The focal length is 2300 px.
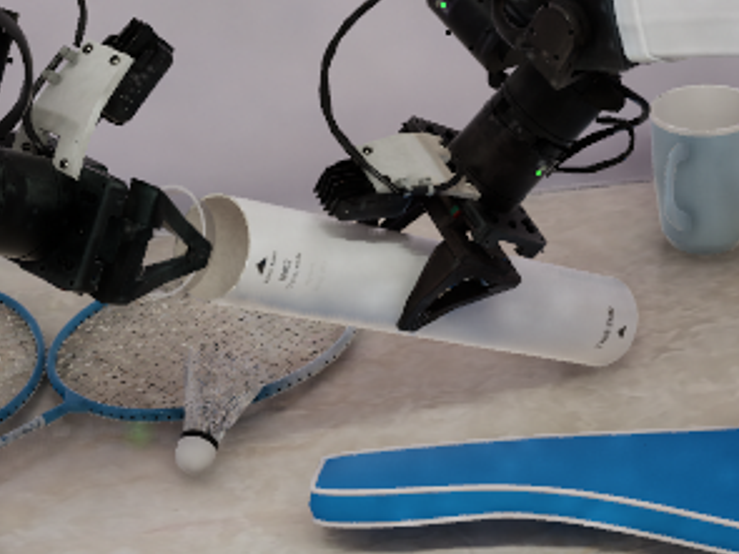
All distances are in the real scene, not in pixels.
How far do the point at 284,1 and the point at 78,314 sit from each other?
1.002 ft

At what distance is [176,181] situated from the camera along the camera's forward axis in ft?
6.240

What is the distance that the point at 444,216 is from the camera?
4.620 feet

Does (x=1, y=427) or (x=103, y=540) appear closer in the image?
(x=103, y=540)

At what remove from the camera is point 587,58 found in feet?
4.363

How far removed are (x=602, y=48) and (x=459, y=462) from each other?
1.002ft

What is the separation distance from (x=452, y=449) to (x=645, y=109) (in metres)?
0.269

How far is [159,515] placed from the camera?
5.017ft

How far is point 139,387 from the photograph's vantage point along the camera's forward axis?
65.79 inches

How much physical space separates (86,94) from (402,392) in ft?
1.541

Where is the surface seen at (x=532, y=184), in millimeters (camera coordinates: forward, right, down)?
(1416, 100, -57)

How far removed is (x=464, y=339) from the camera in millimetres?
1511

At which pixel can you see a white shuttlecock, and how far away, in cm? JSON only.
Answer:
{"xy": [191, 459], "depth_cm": 155.0}

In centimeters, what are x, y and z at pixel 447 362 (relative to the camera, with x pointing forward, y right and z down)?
(166.7, 5.6, 6.2)

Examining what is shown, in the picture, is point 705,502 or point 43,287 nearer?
point 705,502

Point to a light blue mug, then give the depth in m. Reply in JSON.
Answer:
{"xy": [712, 216], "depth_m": 1.745}

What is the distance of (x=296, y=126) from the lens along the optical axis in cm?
188.8

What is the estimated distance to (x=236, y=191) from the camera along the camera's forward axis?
1912 mm

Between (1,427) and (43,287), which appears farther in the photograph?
(43,287)
